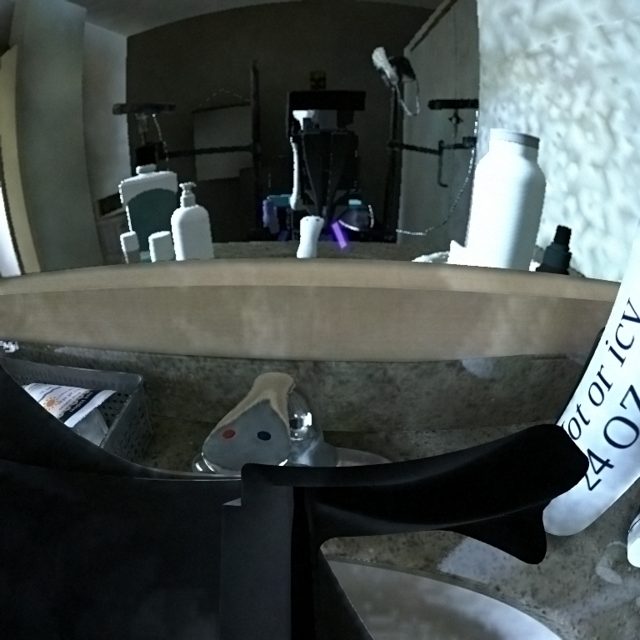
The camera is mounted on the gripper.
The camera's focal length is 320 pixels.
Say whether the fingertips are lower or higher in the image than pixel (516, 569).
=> Higher.
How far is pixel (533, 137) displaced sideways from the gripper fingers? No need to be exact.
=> Right by 15 centimeters.
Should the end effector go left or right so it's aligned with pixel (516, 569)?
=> Right.
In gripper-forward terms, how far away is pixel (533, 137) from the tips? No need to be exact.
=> 10 centimeters.
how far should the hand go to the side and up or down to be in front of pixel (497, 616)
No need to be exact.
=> Right by 14 centimeters, then down by 18 centimeters.
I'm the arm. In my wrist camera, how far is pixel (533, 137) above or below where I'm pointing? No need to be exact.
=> Up by 14 centimeters.
